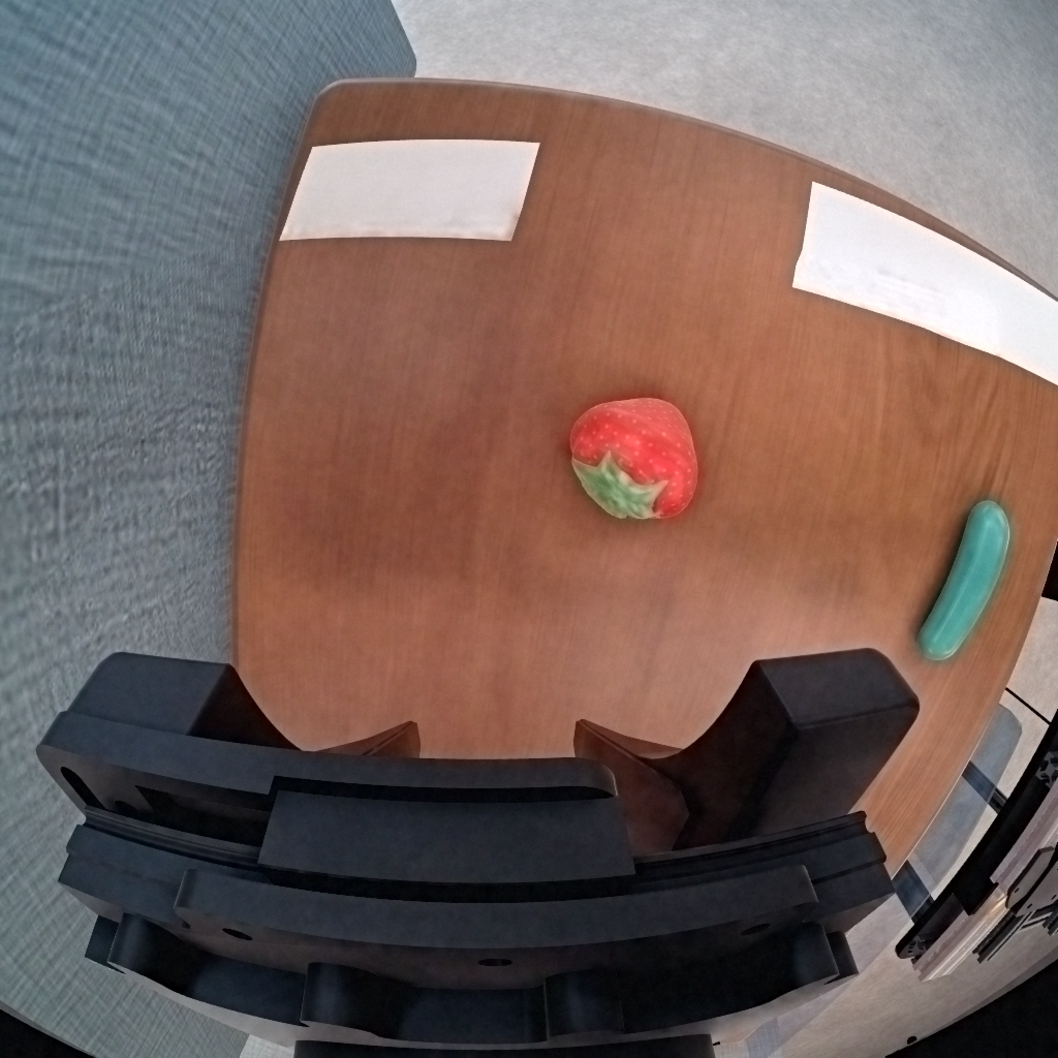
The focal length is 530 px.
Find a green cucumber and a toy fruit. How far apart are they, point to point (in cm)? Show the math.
Green cucumber: pixel (986, 535), depth ~ 16.3 cm
Toy fruit: pixel (610, 459), depth ~ 14.9 cm
Gap in the image plane ~ 16.8 cm
Depth gap = 16.3 - 14.9 = 1.4 cm
Straight-line distance = sqrt(gap in the image plane**2 + depth gap**2) = sqrt(16.8**2 + 1.4**2) = 16.9 cm
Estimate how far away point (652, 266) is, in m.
0.168
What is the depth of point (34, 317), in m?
0.084
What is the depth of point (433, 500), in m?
0.191
